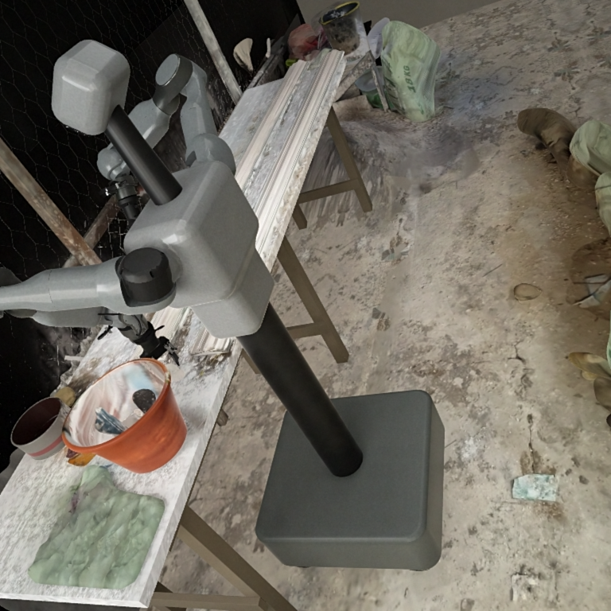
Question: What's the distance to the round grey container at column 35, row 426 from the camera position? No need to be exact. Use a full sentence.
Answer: The distance from the camera to the round grey container at column 35, row 426 is 1.8 m.

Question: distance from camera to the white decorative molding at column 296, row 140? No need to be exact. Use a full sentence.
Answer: The photo places the white decorative molding at column 296, row 140 at a depth of 2.5 m.

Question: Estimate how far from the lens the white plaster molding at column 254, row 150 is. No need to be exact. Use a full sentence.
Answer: The white plaster molding at column 254, row 150 has a depth from the camera of 2.6 m.

